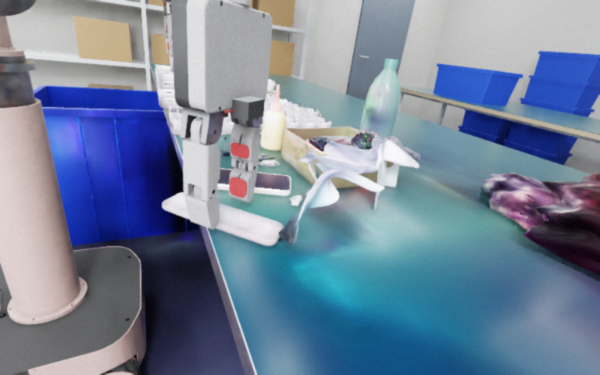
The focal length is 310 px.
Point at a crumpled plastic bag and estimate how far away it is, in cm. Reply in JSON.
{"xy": [339, 163], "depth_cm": 52.0}
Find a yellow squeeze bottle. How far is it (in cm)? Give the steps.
Pixel: (276, 124)
Endpoints: (270, 149), (276, 111)
Apparent size = √((276 - 270)² + (149 - 111)²) = 38 px
True size ≈ 9.8 cm
Depth = focal length × true size / apparent size = 310 × 9.8 / 38 = 79.9 cm
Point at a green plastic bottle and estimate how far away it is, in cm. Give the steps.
Pixel: (381, 117)
Endpoints: (366, 98), (399, 105)
Apparent size = √((399 - 366)² + (105 - 98)²) = 34 px
True size ≈ 8.2 cm
Depth = focal length × true size / apparent size = 310 × 8.2 / 34 = 74.8 cm
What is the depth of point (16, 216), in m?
0.75
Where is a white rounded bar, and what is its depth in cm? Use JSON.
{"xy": [260, 226], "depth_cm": 44.9}
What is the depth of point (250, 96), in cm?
40.7
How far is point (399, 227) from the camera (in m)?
0.52
